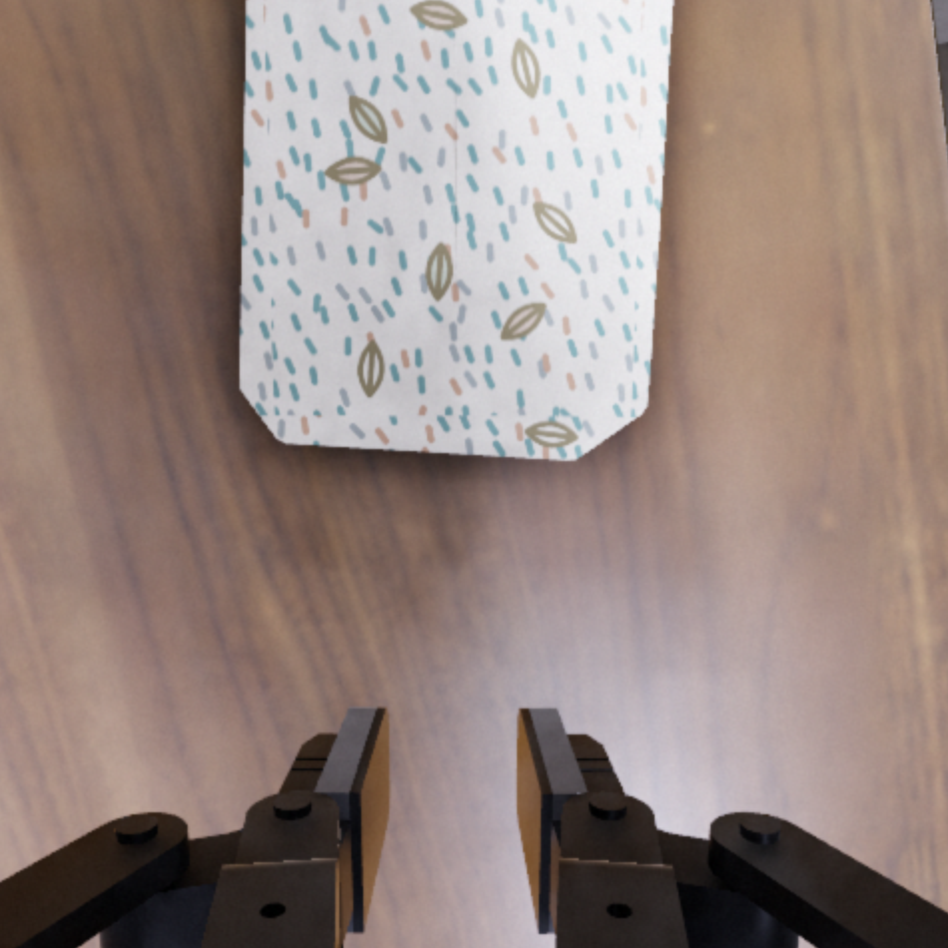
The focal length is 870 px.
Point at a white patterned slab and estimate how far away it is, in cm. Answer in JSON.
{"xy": [448, 324], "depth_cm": 19.0}
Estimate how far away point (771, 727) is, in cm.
21.6
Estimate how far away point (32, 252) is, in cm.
19.9
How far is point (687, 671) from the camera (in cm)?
21.4
